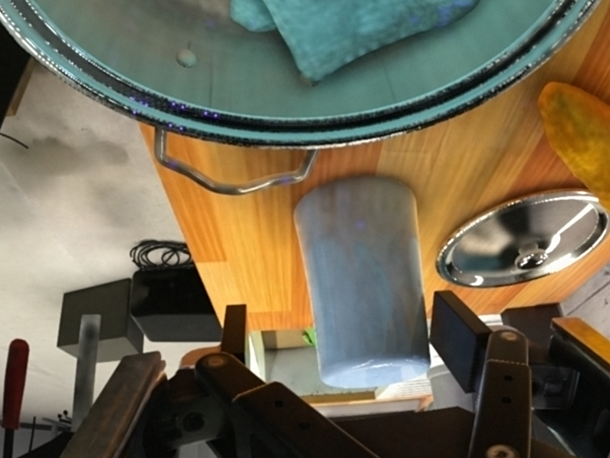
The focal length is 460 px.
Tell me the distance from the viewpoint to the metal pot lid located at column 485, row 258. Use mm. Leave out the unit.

226

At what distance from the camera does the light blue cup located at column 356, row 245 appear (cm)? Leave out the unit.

15.4

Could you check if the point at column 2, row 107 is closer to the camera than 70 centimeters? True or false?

True

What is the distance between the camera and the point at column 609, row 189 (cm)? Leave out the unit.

13.5

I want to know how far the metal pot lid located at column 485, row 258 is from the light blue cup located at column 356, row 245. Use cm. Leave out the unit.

10.4

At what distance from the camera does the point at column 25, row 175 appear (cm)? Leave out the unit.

97.6

